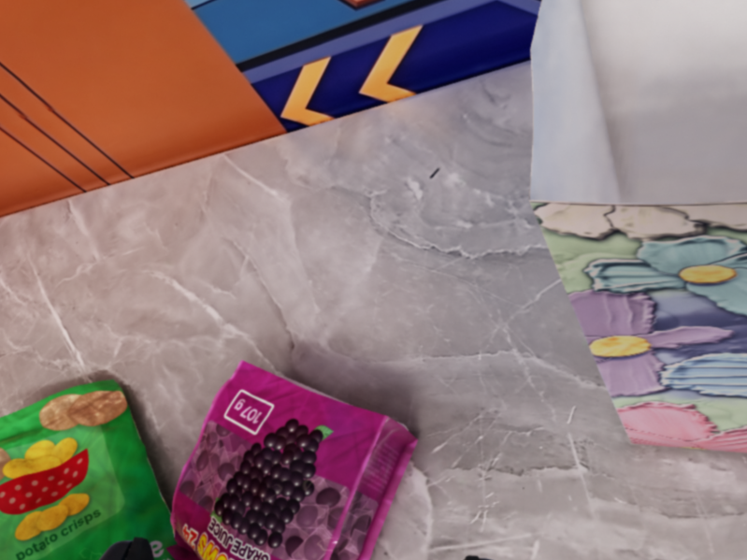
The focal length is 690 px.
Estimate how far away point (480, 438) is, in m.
0.443
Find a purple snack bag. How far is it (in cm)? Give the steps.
Location: (293, 447)
Endpoints: (187, 460), (377, 538)
Size in the image = sqrt((377 - 187)^2 + (538 - 460)^2) = 205 px
Real size ≈ 13.7 cm
Depth = focal length * real size / size in the image = 690 * 13.7 / 205 = 46.1 cm
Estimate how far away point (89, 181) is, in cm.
79.2
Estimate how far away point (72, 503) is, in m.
0.518
